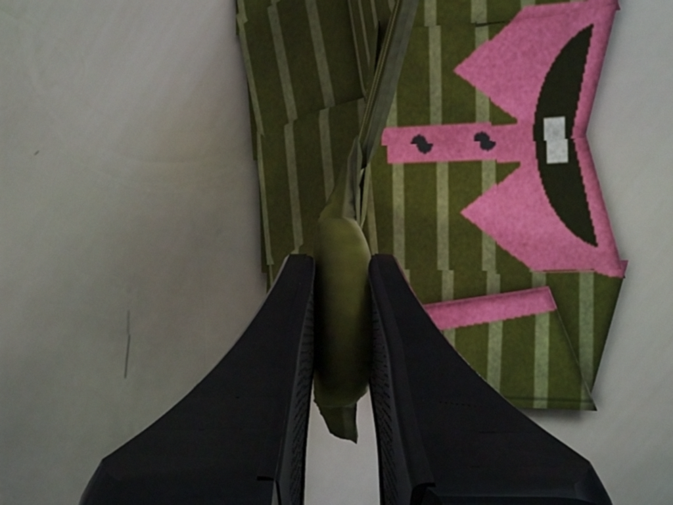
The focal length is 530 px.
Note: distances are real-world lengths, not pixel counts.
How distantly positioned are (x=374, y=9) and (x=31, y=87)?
0.838 ft

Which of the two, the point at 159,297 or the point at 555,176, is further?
the point at 159,297

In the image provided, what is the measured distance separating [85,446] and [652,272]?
1.260ft

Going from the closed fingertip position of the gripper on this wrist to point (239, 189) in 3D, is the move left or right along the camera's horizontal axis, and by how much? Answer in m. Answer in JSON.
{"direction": "left", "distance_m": 0.063}

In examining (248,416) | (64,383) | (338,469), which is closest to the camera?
(248,416)

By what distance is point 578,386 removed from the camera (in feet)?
1.001

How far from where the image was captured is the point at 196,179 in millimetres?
341

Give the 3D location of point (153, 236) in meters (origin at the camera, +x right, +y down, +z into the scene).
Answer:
(-0.121, -0.011, 0.349)

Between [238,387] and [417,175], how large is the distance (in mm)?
251

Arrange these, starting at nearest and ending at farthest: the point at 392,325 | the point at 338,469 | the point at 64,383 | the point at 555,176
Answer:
the point at 392,325 < the point at 555,176 < the point at 338,469 < the point at 64,383

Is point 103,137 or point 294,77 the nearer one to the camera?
point 294,77

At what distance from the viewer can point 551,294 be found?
0.998ft

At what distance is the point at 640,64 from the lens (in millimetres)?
295

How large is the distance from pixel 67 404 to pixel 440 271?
0.273 meters

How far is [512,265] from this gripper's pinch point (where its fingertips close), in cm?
20.8

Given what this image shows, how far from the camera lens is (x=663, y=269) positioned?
30.1 centimetres

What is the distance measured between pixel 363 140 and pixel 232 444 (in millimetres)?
99

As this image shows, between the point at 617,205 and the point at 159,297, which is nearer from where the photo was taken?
the point at 617,205

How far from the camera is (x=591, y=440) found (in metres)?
0.316

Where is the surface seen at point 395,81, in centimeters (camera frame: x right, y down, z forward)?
(1.6, -4.6, 14.3)

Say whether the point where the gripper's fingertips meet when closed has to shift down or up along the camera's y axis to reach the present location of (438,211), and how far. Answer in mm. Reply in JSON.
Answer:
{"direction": "up", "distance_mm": 32}

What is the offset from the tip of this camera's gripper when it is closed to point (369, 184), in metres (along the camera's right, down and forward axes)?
(0.017, -0.044, 0.156)

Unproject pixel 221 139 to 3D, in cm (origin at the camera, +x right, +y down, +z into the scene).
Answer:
(-7.3, -7.2, 33.6)

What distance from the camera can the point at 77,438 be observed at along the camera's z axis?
14.59 inches

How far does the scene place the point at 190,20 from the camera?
0.333m

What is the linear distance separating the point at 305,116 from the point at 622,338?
0.224m

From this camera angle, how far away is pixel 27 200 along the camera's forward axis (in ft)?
1.186
